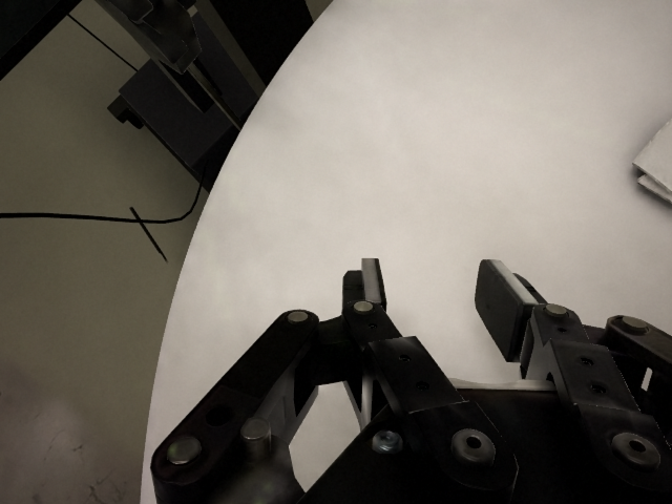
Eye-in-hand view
How far away from the viewer does the spot at (x=503, y=347) sit?
Answer:
about 138 mm
Quick one: the spot at (x=0, y=421) or the spot at (x=221, y=407), which is farther out from the camera?
Answer:
the spot at (x=0, y=421)
When you look at this photo, can you tell me which of the two, the spot at (x=90, y=201) or the spot at (x=377, y=473), is positioned farther away from the camera that took it?
Answer:
the spot at (x=90, y=201)
